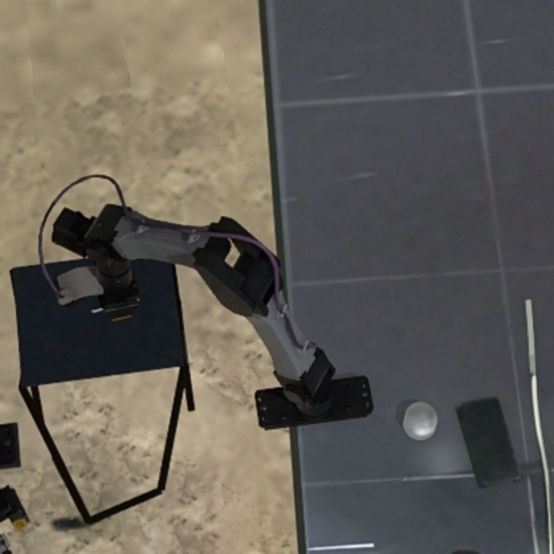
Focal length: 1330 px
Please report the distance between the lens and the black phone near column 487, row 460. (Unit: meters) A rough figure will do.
Close to 2.3 m.

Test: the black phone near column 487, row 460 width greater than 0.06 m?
Yes

